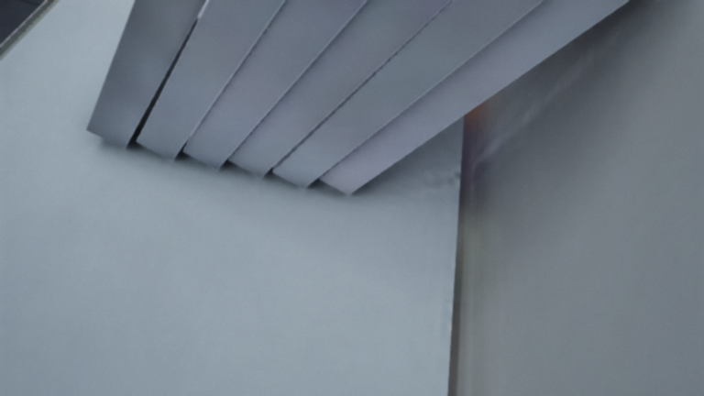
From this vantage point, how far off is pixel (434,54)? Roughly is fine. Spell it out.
six inches
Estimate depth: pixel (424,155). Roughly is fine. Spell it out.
ten inches
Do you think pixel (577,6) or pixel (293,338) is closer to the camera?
pixel (577,6)
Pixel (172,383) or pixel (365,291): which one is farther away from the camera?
pixel (365,291)
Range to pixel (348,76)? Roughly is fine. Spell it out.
six inches
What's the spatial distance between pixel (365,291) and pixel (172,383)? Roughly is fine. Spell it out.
four inches
